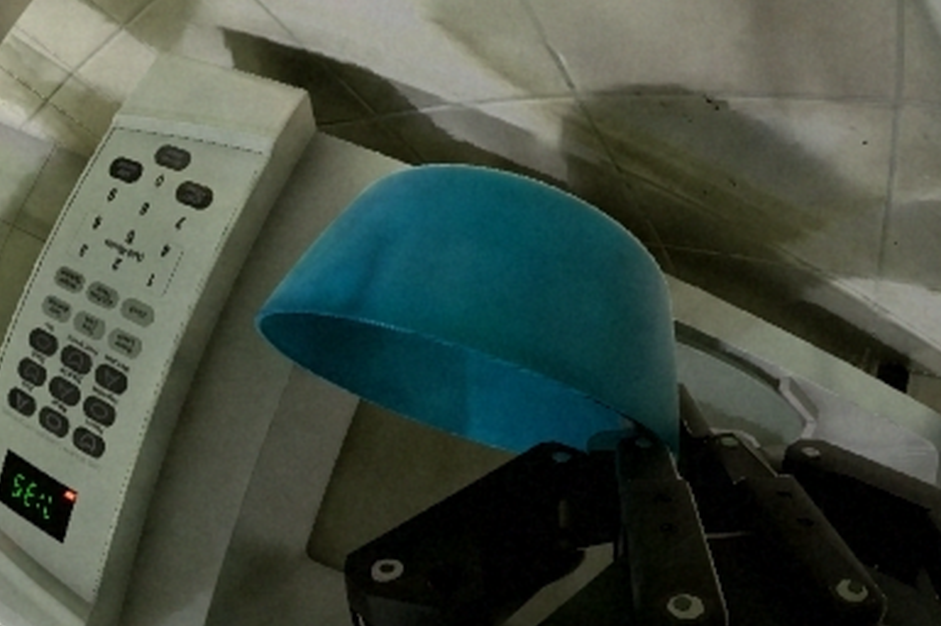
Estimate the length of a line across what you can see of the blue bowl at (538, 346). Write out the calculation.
Physical size ≈ 8.8 cm
Edges: (313, 242), (676, 372)
Size in the image = √((676 − 313)² + (372 − 242)²) = 386 px
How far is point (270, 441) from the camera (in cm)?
20.8
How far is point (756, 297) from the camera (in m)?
0.299
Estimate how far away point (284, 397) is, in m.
0.209
